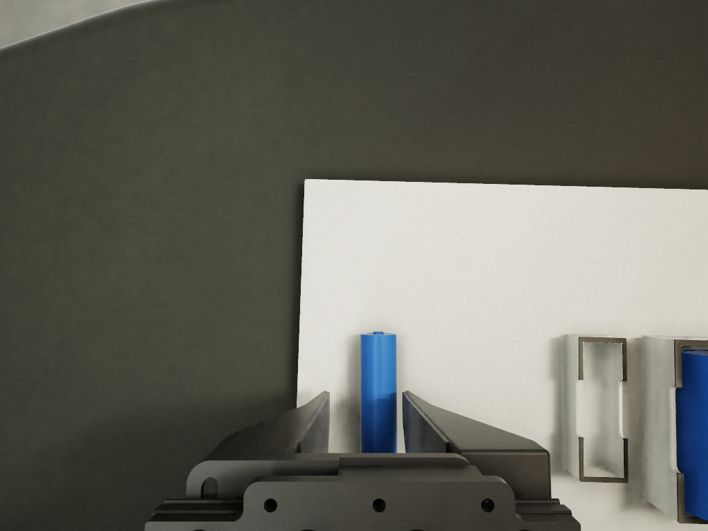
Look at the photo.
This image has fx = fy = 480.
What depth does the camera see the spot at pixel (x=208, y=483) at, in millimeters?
About 101 millimeters.
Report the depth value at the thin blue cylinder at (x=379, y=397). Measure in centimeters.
About 18.1 centimeters.
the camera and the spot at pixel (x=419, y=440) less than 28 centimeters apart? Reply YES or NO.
YES.
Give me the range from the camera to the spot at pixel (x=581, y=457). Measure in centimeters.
About 18.1 centimeters.
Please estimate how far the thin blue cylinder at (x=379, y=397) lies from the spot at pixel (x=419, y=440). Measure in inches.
About 1.4 inches.
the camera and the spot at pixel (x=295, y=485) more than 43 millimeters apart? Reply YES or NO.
YES.
